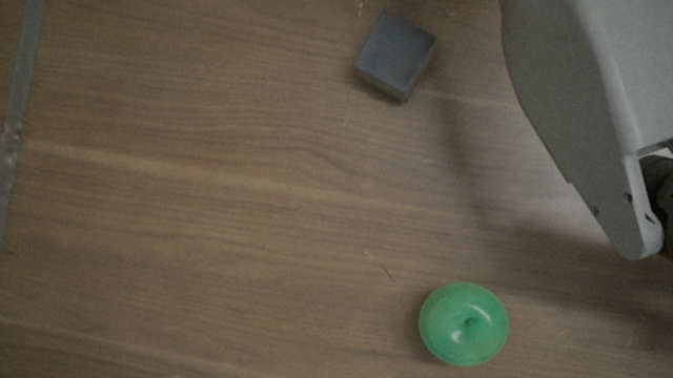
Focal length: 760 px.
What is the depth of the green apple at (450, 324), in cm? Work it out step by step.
Physical size ≈ 7.3 cm
Edges: (418, 324), (508, 324)
Size in pixels = 508 − 418 = 90 px
Depth = focal length × physical size / size in pixels = 760 × 7.3 / 90 = 61.6 cm
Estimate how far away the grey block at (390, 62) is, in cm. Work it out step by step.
Physical size ≈ 6.6 cm
Edges: (377, 87), (412, 24)
Size in pixels = √((412 − 377)² + (87 − 24)²) = 72 px
Depth = focal length × physical size / size in pixels = 760 × 6.6 / 72 = 69.7 cm
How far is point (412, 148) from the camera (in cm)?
69.3
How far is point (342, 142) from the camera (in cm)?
70.1
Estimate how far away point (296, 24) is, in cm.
71.1
